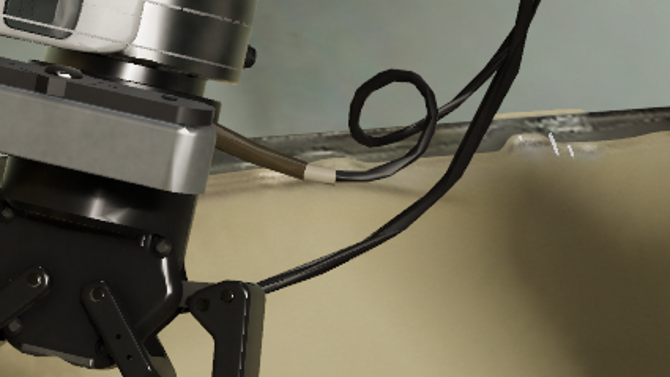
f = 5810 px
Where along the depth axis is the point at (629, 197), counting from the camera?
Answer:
9.0 ft
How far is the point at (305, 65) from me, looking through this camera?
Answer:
13.2 ft
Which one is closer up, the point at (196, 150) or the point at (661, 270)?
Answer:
the point at (196, 150)
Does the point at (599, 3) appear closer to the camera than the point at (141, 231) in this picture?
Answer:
nope
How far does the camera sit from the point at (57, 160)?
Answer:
7.0 ft
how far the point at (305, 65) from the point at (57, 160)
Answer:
6.2 ft
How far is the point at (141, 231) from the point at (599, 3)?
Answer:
6.4 ft
